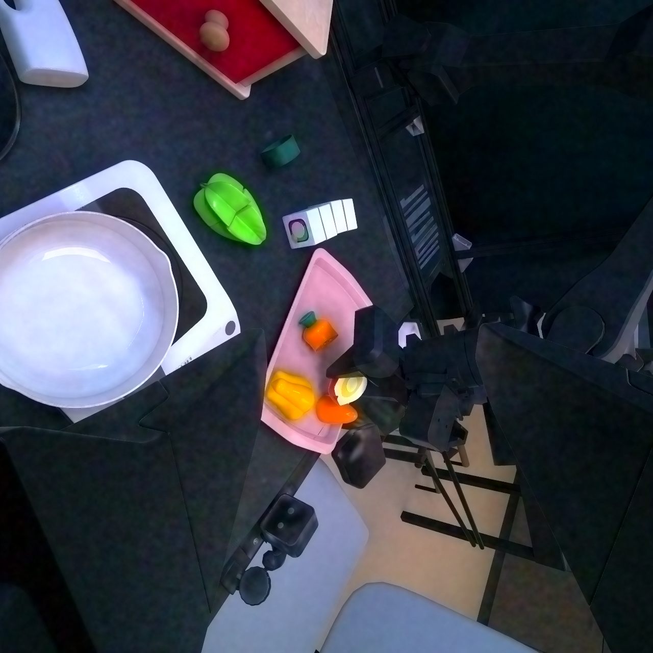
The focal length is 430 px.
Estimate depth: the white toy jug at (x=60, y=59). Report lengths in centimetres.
Around 27.6 cm.
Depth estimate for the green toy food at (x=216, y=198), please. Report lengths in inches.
Looks like 14.3 in.
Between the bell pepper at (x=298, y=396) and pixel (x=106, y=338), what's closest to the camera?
Closer: pixel (x=106, y=338)
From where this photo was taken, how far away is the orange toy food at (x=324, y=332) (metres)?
Close to 0.476 m.
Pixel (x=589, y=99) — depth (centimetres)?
The depth is 62.1 cm.
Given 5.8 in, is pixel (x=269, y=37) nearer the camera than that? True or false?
False.
